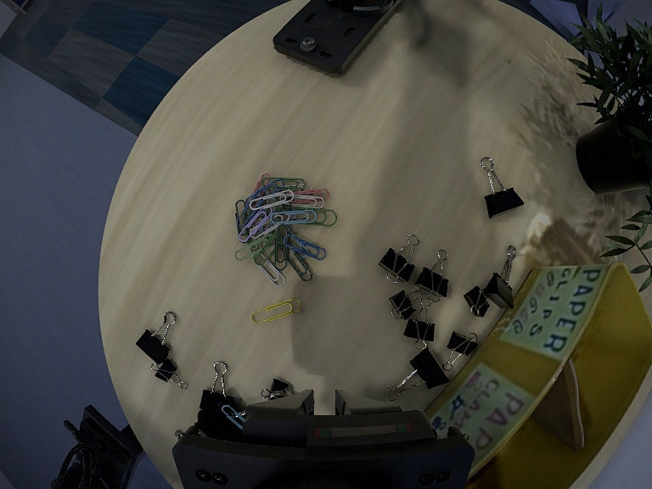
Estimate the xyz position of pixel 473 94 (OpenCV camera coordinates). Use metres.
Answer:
(0.140, -0.142, 0.221)

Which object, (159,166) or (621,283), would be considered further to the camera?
(159,166)

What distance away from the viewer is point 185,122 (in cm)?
22.2

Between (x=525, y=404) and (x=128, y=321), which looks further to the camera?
(x=128, y=321)

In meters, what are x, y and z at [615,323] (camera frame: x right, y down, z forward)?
(0.253, 0.069, 0.151)

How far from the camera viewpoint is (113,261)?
217mm

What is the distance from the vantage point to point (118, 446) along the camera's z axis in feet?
0.629

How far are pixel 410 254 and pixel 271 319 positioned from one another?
0.117 m

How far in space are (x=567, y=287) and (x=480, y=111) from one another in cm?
17.1

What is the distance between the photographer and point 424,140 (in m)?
0.219

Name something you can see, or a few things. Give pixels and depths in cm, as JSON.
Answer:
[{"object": "green plant", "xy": [611, 170], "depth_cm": 17.0}, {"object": "medium black binder clip", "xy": [507, 201], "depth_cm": 20.4}, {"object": "small black binder clip", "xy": [396, 267], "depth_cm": 20.3}]

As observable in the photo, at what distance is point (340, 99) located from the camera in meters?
0.221

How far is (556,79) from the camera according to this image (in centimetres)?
22.2

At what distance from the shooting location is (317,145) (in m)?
0.219

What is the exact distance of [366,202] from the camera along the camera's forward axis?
217 millimetres

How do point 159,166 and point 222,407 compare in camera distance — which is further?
point 159,166

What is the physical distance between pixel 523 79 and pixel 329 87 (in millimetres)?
215

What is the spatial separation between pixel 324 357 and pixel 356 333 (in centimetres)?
3.1
